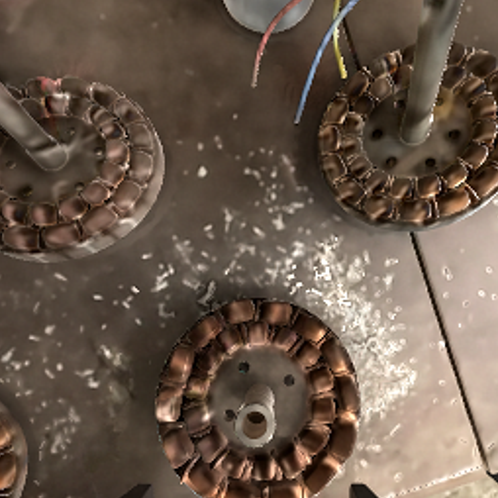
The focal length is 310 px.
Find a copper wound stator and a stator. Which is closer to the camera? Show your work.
Copper wound stator: pixel (214, 381), depth ≈ 20.7 cm
Stator: pixel (38, 148), depth ≈ 18.6 cm
Depths: 18.6 < 20.7
Closer: stator
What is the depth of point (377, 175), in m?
0.202
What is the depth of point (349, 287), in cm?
24.9
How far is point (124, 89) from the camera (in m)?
0.244
